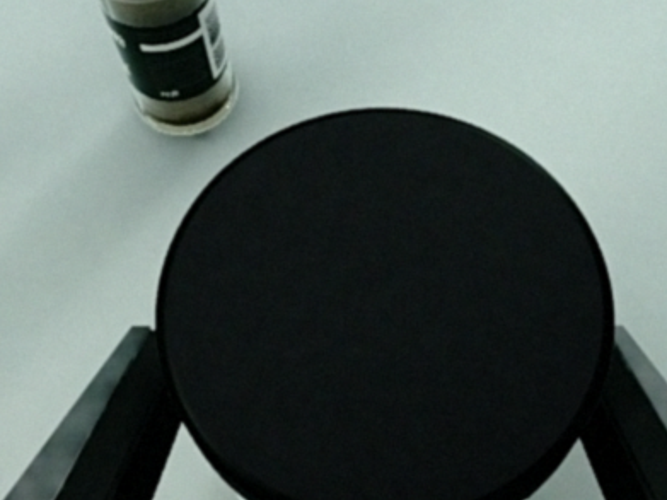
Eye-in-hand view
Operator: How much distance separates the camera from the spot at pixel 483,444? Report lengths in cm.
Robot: 14.7 centimetres.
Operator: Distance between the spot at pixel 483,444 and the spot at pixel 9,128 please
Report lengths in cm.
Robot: 25.0 centimetres.
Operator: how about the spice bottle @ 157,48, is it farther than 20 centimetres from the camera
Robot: Yes.
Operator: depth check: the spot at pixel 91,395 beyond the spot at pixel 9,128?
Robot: No.
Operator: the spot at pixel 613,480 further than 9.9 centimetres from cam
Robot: Yes.
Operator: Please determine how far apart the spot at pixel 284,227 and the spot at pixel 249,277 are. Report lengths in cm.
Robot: 1.2 centimetres.
